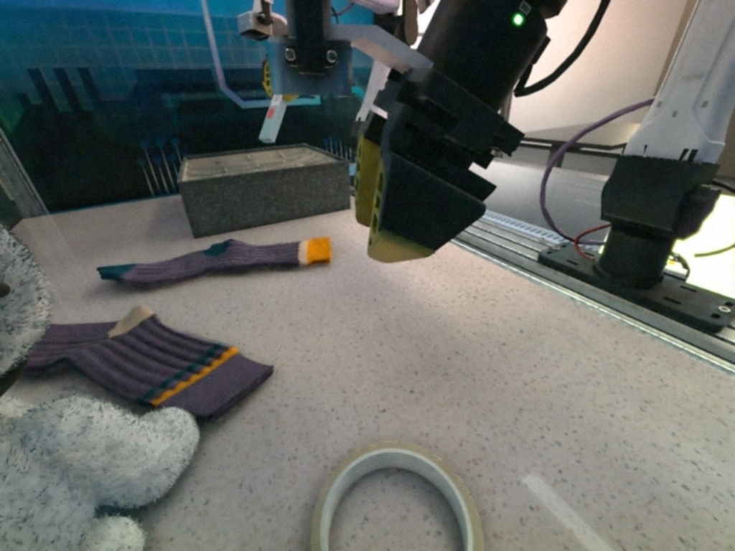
* **the small pale block at (273, 115) / the pale ring at (370, 455) distance:** 0.55 m
* **measured depth of the small pale block at (273, 115):** 0.55 m
* **distance from camera to the grey fabric organizer box at (236, 175):** 0.57 m
* **camera depth of the pale ring at (370, 455):** 0.21 m
* **depth reading for the purple sock at (273, 255):** 0.49 m
* **shallower of pixel (309, 251) and pixel (689, 331):** pixel (689, 331)
